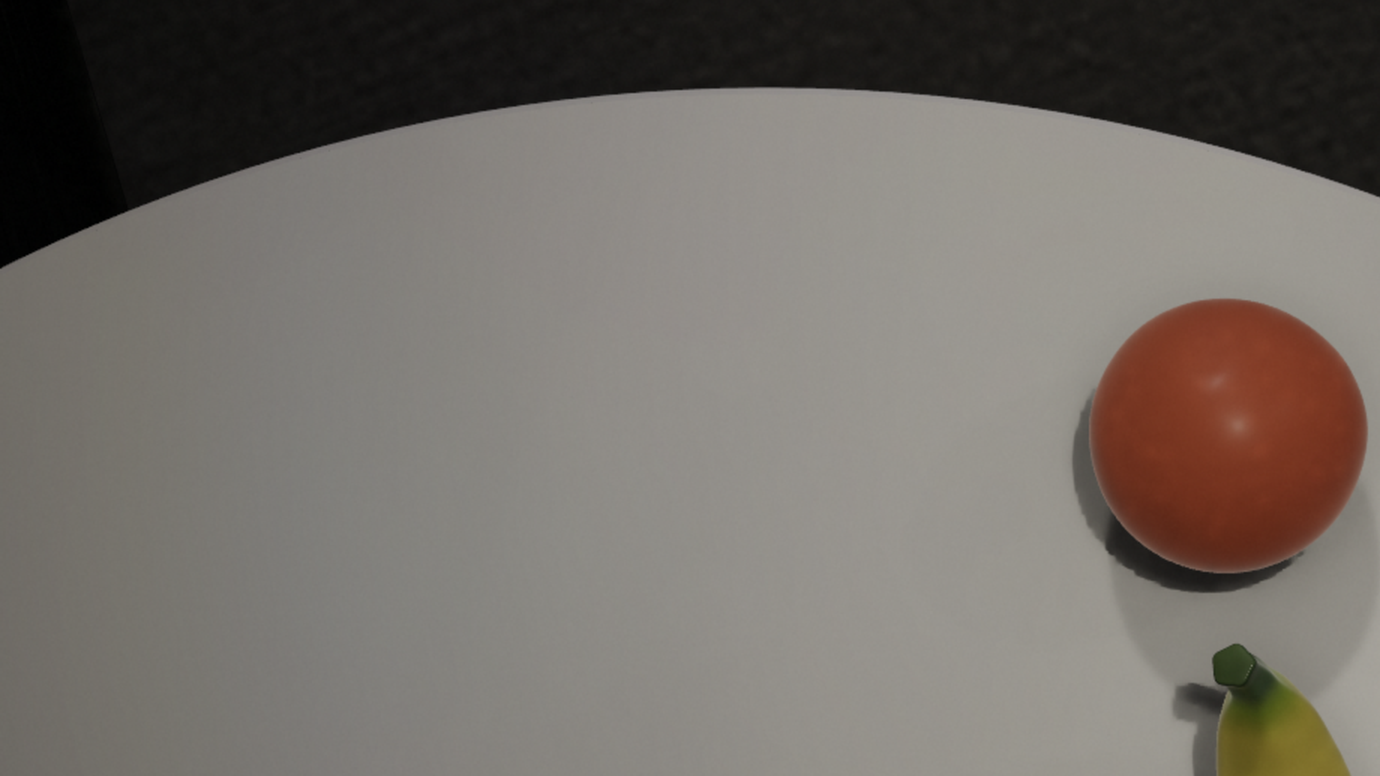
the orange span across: 2.8 in
